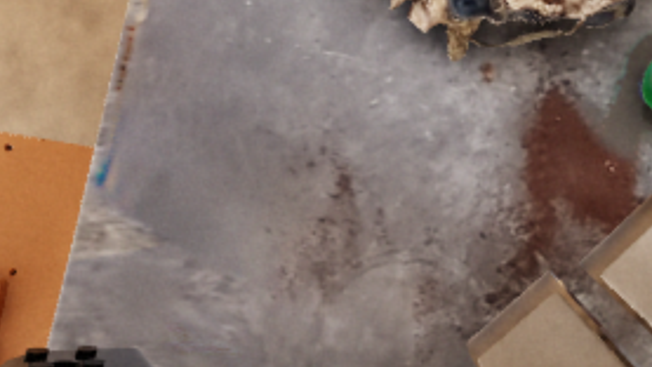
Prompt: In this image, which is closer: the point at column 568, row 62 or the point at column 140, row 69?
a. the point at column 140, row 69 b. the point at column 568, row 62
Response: b

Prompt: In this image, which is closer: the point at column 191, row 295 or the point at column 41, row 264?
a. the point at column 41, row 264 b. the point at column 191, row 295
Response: b

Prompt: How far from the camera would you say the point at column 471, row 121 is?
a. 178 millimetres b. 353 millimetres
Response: a

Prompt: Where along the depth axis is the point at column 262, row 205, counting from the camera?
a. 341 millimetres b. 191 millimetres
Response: b

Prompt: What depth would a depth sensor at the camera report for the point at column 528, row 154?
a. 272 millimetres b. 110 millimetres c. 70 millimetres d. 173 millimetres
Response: d

